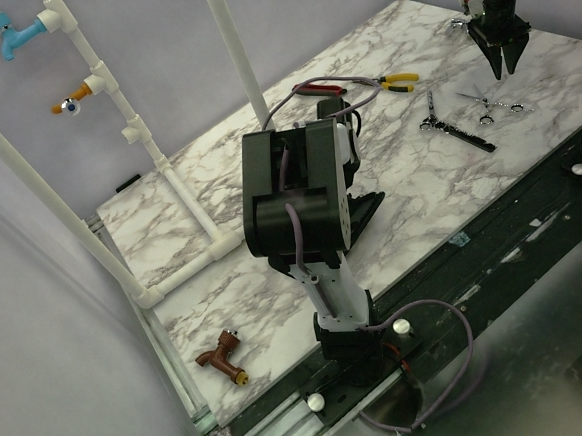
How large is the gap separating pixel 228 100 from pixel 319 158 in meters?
0.919

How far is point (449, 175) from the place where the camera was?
92.8 cm

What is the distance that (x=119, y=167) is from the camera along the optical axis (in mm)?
1167

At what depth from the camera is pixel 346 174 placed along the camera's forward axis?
2.283 feet

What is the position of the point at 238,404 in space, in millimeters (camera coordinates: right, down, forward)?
(-86, 304, 738)

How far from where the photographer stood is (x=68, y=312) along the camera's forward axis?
0.641m

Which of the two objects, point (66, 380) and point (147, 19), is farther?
point (147, 19)

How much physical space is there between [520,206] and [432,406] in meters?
0.402

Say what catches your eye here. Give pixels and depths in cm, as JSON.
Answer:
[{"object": "silver scissors", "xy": [486, 102], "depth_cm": 102.1}, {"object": "brown faucet", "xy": [230, 341], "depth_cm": 77.8}, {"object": "black comb", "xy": [487, 148], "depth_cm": 94.2}]

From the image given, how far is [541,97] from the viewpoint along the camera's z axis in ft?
3.267

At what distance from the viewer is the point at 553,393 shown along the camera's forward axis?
0.639m

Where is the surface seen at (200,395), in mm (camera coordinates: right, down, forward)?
(-157, 309, 780)

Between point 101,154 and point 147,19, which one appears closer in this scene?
point 147,19

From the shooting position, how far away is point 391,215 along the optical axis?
90.2cm

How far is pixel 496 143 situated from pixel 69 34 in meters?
0.892

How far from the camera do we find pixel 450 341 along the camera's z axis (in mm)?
717

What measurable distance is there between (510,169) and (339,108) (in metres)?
0.394

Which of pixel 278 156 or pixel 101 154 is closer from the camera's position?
pixel 278 156
